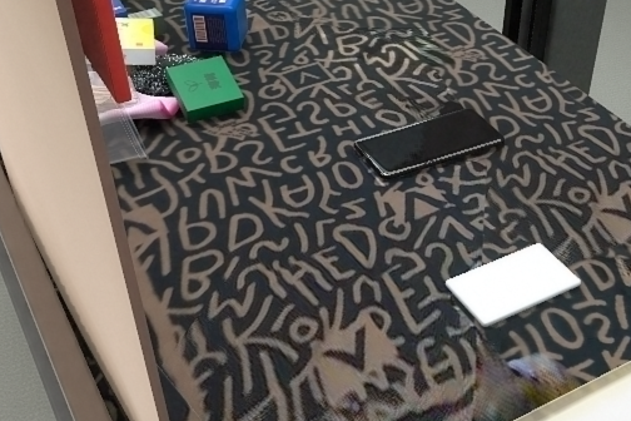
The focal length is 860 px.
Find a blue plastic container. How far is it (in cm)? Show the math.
Position in the image: (214, 29)
Endpoints: (185, 19), (246, 19)
Size in the image = 246 − 185 = 61 px
Actual size ≈ 6.7 cm
Depth = focal length × actual size ÷ size in the image = 860 × 6.7 ÷ 61 = 94.5 cm
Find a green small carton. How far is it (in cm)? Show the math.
Position in the image: (200, 95)
Endpoints: (174, 96), (235, 81)
Size in the image = √((235 − 174)² + (96 − 81)²) = 63 px
Actual size ≈ 6.1 cm
Depth = focal length × actual size ÷ size in the image = 860 × 6.1 ÷ 63 = 83.3 cm
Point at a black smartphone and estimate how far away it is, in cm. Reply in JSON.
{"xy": [403, 154], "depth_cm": 79.7}
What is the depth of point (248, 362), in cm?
61.2
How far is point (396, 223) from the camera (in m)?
0.73
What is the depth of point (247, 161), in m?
0.80
